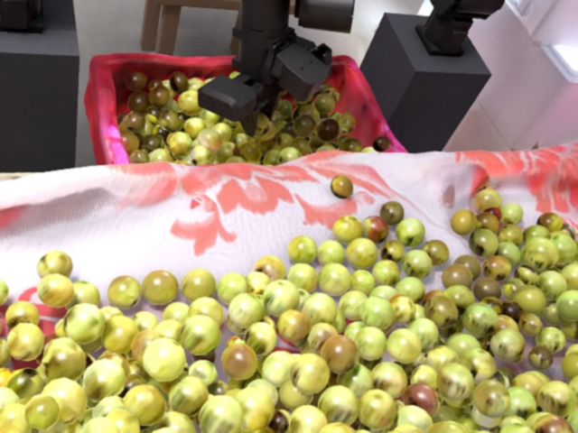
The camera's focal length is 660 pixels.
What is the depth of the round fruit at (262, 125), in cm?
84.0
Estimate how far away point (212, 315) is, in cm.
57.8
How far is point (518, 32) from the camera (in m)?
1.172
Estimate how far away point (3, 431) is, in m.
0.456
